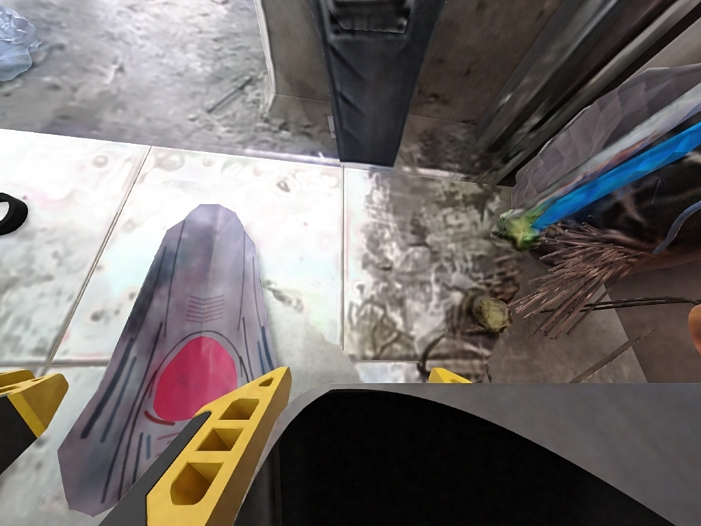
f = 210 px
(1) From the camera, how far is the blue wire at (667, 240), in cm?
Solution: Its depth is about 25.8 cm.
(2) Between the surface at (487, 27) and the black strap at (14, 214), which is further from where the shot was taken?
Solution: I'd go with the surface at (487, 27).
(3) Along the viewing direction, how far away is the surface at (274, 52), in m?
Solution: Depth: 0.585 m.
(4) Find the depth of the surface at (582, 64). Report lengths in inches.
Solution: Maybe 16.0 in.
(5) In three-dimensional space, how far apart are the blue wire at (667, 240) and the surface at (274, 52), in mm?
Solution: ~895 mm
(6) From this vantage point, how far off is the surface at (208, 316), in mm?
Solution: It's roughly 320 mm from the lens.
